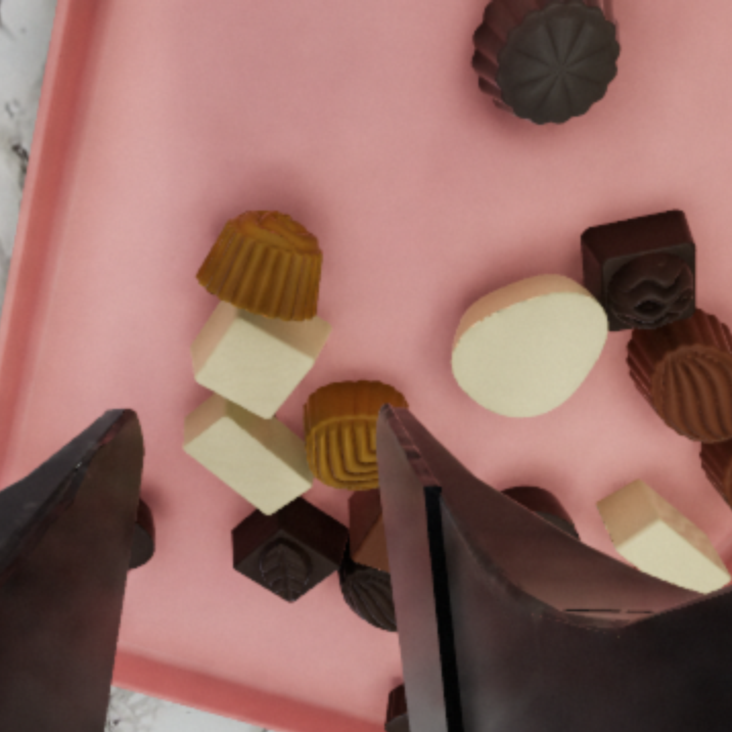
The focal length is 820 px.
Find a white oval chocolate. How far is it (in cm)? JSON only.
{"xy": [499, 367], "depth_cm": 19.6}
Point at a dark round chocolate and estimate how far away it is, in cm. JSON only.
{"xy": [522, 50], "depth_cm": 15.3}
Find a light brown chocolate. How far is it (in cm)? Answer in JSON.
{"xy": [256, 272], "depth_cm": 17.8}
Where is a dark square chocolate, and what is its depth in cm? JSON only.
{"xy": [659, 281], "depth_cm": 17.5}
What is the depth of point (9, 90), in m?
0.186
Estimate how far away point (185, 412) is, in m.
0.232
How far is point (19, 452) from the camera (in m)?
0.246
